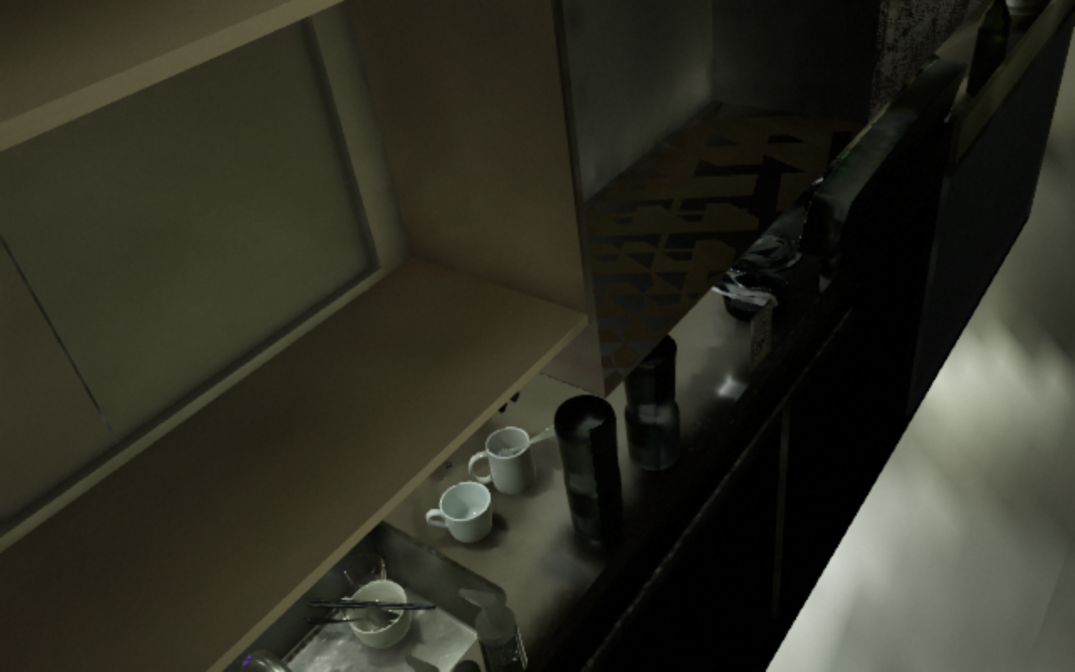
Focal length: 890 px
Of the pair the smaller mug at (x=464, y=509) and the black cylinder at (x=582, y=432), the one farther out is the smaller mug.
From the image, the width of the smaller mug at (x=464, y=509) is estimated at 0.10 metres.
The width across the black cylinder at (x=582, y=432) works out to 0.09 metres.
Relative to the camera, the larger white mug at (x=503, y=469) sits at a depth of 1.59 metres.
